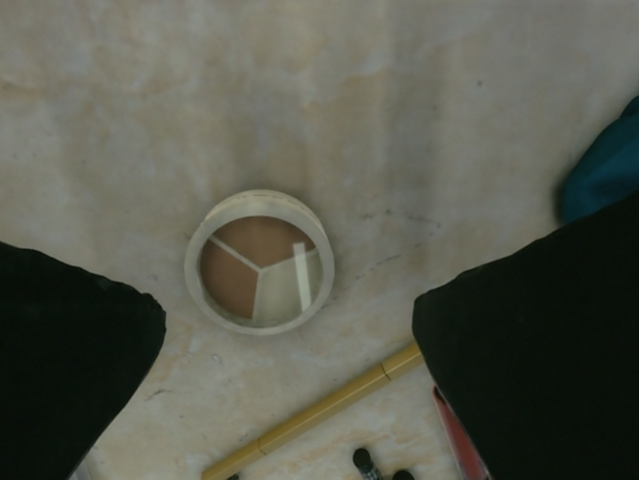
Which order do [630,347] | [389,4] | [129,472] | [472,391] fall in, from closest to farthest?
[630,347], [472,391], [389,4], [129,472]

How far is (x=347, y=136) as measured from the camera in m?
0.104

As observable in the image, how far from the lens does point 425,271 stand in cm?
12.9

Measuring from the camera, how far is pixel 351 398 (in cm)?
14.1

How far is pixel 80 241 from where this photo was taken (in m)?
0.105

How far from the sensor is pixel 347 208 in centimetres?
11.4

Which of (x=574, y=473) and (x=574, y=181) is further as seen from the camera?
(x=574, y=181)

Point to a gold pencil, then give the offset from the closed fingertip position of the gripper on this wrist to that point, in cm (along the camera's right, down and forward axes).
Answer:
[294,430], offset (-0.3, 7.8, 6.2)

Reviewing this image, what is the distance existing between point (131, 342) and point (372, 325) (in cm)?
9.7

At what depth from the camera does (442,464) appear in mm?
180

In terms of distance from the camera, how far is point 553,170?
4.69 inches

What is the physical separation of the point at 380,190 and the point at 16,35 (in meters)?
0.122

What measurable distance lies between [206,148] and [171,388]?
0.111 metres

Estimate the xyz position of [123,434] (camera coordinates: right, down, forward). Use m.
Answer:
(-0.098, 0.096, 0.142)

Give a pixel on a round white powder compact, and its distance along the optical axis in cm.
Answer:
(310,212), 10.4 cm

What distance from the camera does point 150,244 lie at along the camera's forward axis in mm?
109

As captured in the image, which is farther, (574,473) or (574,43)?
(574,43)

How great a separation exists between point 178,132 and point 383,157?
0.231ft

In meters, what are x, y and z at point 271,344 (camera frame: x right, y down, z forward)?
(-0.022, 0.047, 0.133)
